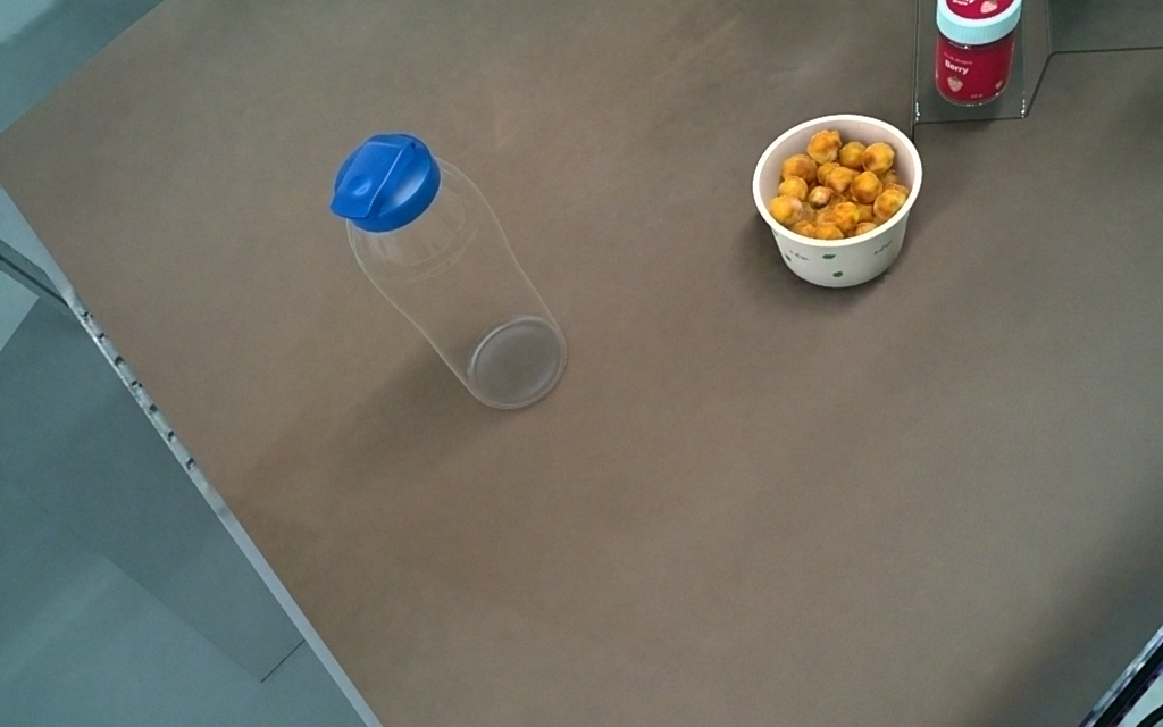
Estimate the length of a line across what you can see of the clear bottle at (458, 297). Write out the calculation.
Actual size ≈ 8.1 cm
Edges: (417, 327), (515, 257)
Apparent size = √((515 − 417)² + (327 − 257)²) = 120 px
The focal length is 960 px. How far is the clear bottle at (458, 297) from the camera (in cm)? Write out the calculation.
Depth = focal length × actual size / apparent size = 960 × 8.1 / 120 = 64.8 cm
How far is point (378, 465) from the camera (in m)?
0.765
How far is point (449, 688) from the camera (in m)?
0.664
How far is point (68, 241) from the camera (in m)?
1.000
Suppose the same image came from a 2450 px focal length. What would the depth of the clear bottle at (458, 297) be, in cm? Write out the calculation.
Depth = focal length × actual size / apparent size = 2450 × 8.1 / 120 = 165.4 cm
